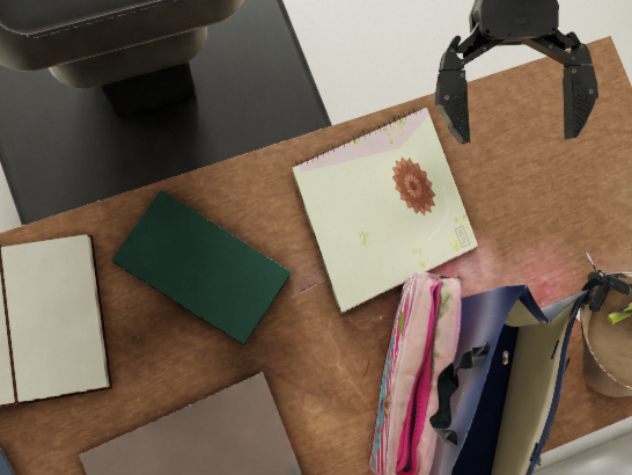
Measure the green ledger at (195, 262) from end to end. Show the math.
Real size ≈ 19.7 cm
Edge pixels: (135, 224), (268, 309)
Apparent size = sqrt((268 - 135)^2 + (309 - 224)^2) = 158 px
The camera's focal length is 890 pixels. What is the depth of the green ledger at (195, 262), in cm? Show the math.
Distance from the camera = focal length * real size / apparent size = 890 * 19.7 / 158 = 111.0 cm
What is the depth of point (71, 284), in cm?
108.7
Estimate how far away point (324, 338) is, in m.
1.135
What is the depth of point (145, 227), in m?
1.109
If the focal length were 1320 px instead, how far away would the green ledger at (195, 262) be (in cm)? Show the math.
Distance from the camera = focal length * real size / apparent size = 1320 * 19.7 / 158 = 164.6 cm
